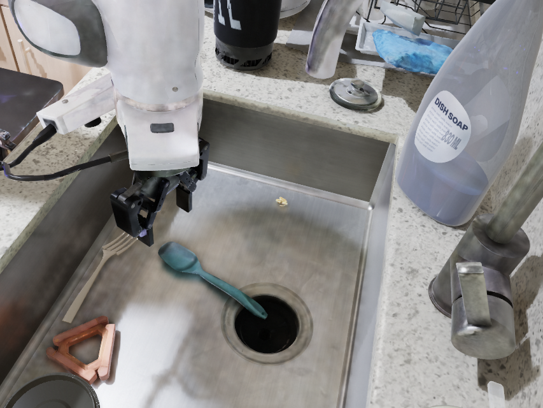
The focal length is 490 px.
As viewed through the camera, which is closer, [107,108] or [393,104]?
[107,108]

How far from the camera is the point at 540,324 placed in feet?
1.452

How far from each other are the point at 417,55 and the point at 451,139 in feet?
0.697

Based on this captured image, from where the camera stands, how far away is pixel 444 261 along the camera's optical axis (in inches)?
22.36

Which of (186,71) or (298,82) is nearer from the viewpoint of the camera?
(186,71)

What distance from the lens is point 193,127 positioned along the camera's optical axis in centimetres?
45.6

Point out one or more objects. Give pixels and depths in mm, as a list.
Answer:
- dish soap bottle (433, 155): 572 mm
- faucet handle (472, 335): 422 mm
- teal utensil (183, 262): 709 mm
- blue cloth (398, 52): 703 mm
- fork (72, 313): 630 mm

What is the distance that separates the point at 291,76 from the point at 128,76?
0.405 metres

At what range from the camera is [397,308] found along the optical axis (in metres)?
0.517

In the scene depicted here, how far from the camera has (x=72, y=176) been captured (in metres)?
0.603

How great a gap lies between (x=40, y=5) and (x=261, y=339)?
0.487 meters

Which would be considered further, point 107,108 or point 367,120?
point 367,120

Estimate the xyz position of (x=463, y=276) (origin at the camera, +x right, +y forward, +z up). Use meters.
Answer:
(0.146, 0.380, -0.055)

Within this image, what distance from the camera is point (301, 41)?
87.2 centimetres

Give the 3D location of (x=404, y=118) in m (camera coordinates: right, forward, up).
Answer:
(0.200, 0.751, 0.129)

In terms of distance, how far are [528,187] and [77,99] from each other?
1.420ft

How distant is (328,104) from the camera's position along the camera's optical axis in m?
0.754

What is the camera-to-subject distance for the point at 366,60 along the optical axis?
850mm
